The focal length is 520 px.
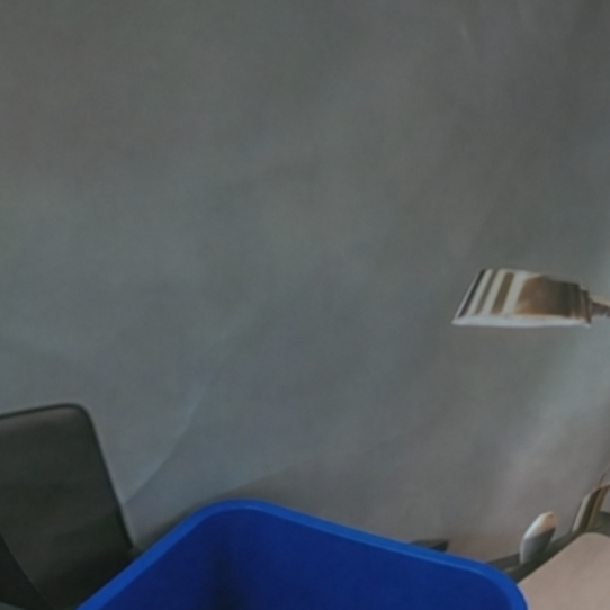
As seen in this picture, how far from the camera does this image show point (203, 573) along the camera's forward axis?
1.128 feet

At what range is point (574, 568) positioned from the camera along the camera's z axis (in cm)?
56.4

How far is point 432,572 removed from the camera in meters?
0.30

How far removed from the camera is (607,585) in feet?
1.72

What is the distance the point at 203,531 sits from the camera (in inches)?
13.53

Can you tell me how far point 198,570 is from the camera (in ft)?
1.11

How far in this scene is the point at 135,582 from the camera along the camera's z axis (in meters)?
0.28

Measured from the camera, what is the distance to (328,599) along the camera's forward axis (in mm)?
344

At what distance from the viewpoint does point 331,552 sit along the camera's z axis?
334 mm
